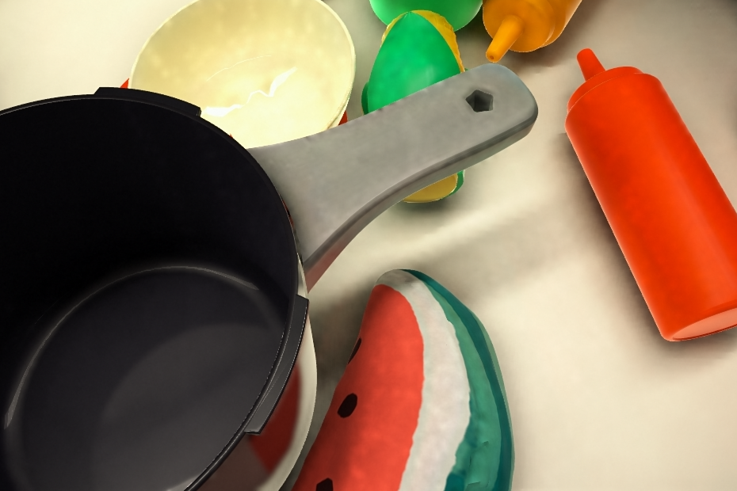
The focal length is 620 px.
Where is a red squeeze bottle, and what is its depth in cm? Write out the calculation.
Position in the image: (681, 214)
Edges: (604, 68), (726, 329)
Size in pixels = √((726 − 604)² + (329 − 68)²) = 288 px
True size ≈ 9.6 cm
Distance from the camera = focal length × true size / size in pixels = 620 × 9.6 / 288 = 20.7 cm
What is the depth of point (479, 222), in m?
0.230
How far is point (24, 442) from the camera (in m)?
0.196
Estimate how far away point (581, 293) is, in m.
0.216
